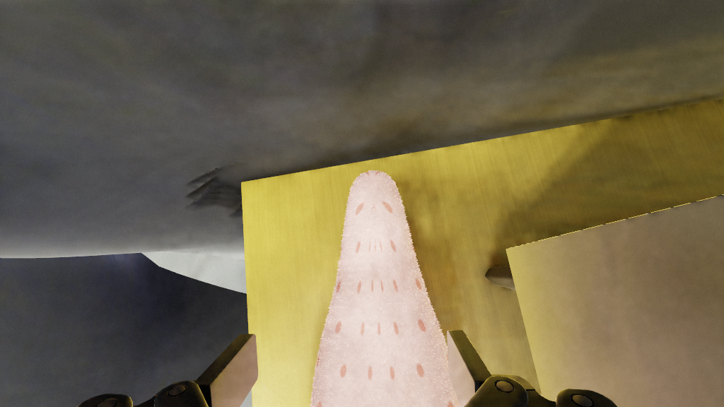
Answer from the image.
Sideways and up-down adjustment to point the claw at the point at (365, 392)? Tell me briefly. 2 millimeters to the right and 92 millimeters down should do it.
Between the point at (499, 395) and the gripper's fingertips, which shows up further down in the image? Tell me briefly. In the image, the point at (499, 395) appears further down.
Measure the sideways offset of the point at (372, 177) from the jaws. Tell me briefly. Looks like 8 millimeters to the right.
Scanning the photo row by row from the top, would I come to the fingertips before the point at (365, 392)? Yes.
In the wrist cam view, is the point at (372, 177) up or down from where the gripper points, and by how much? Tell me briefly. Go 83 millimeters up.
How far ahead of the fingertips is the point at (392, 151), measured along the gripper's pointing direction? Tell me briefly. Roughly 319 millimeters ahead of the tips.
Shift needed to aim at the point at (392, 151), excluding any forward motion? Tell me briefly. The offset is 34 millimeters to the right and 127 millimeters up.
